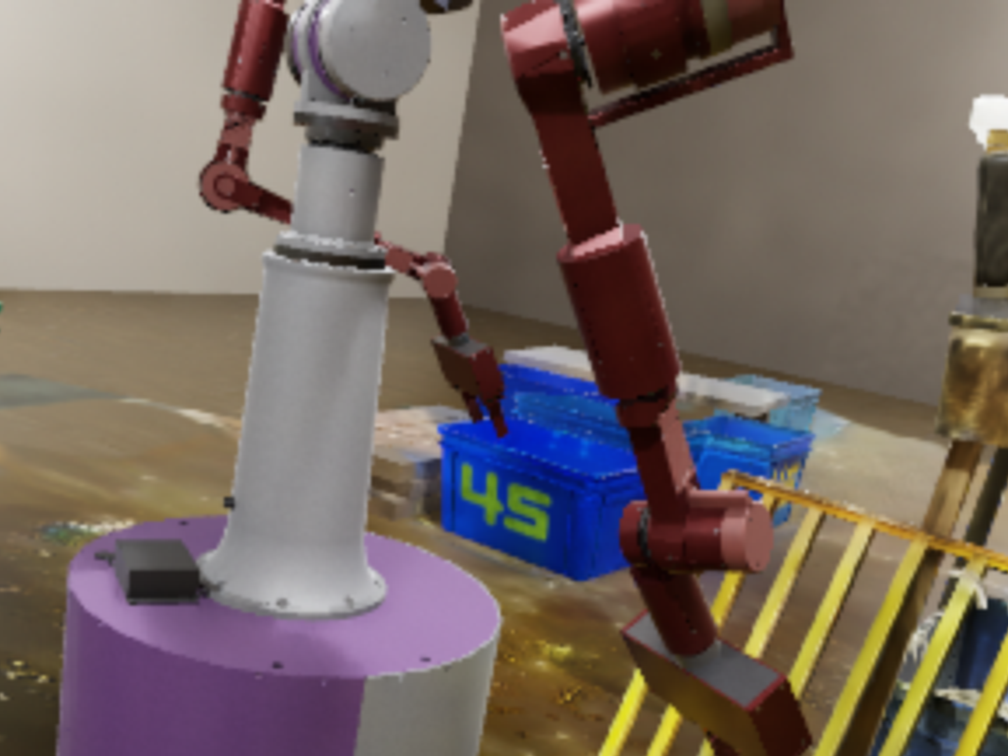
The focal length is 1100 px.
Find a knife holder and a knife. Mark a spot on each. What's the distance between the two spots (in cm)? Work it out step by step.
Knife holder: pixel (985, 351), depth ≈ 98.2 cm
Knife: pixel (999, 225), depth ≈ 94.2 cm
Offset across the image ≈ 10.3 cm
Depth offset = 98.2 - 94.2 = 4.0 cm
Total distance = √(offset across the image² + depth offset²) = √(10.3² + 4.0²) = 11.0 cm
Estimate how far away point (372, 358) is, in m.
1.315
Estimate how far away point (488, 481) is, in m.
2.687
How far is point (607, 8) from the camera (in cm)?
63.7
